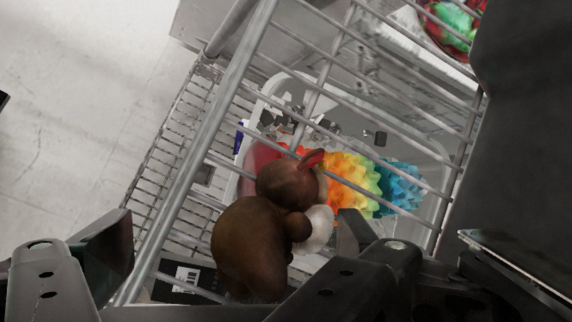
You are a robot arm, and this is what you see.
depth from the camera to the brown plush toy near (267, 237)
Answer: ~6.7 in
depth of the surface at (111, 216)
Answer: ~5.2 in
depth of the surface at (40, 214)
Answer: ~32.0 in
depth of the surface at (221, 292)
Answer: ~26.5 in
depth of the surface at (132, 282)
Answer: ~7.4 in
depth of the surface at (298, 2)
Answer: ~9.1 in
